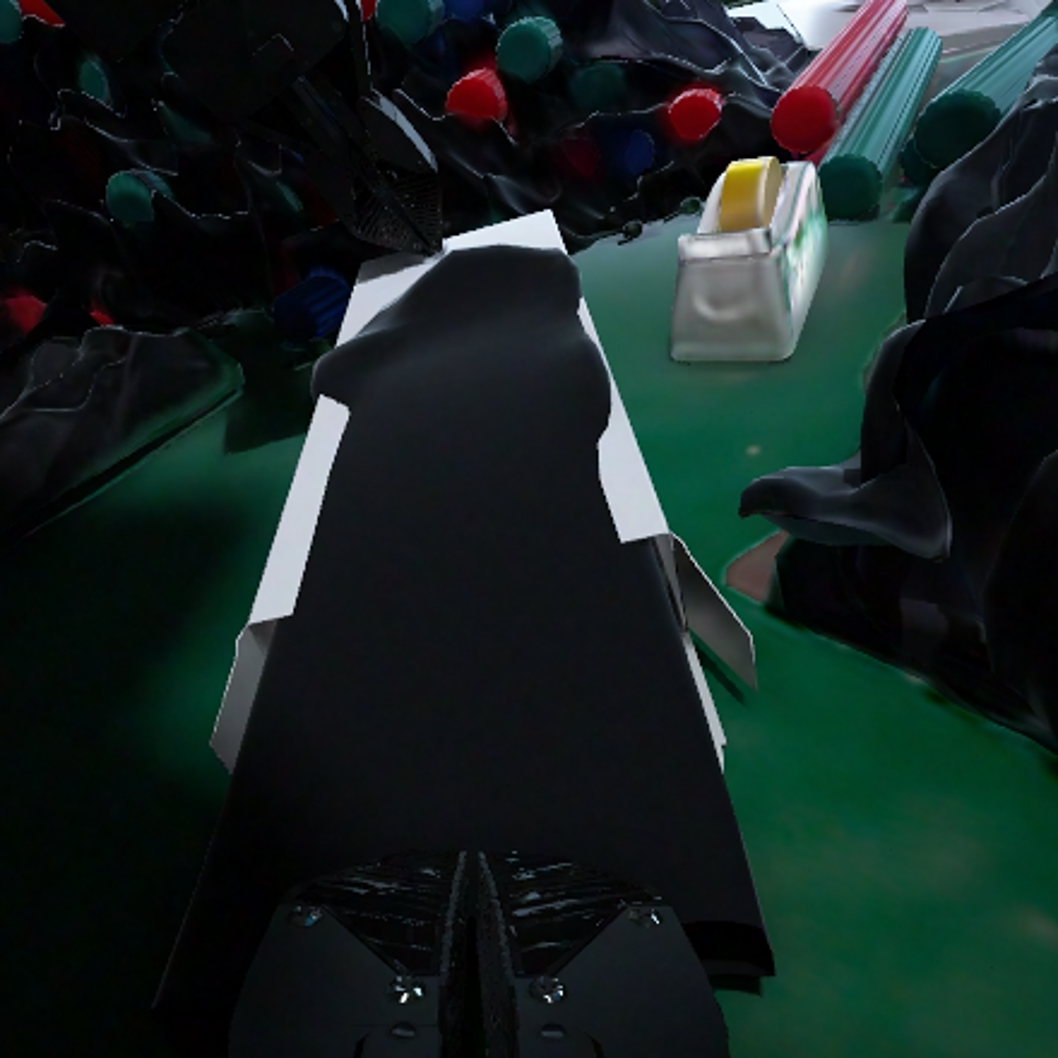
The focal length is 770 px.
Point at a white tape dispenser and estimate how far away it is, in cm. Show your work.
Position in the image: (775, 207)
Edges: (741, 362), (762, 156)
Apparent size = √((762 - 741)² + (362 - 156)²) = 207 px
Actual size ≈ 9.9 cm
Distance from the camera = focal length × actual size / apparent size = 770 × 9.9 / 207 = 36.8 cm
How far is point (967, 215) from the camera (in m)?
0.245
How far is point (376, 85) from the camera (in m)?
0.528
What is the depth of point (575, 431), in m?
0.258
